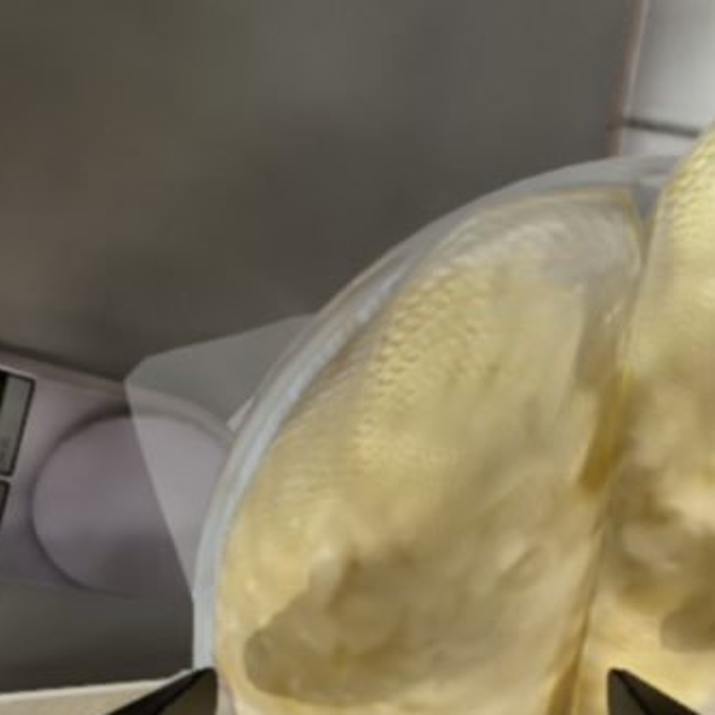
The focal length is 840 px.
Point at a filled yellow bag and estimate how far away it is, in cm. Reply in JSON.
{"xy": [466, 461], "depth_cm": 11.9}
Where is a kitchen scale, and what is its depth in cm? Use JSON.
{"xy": [35, 481], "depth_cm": 57.3}
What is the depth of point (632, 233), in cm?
13.5
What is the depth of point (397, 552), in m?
0.12
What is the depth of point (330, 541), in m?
0.12
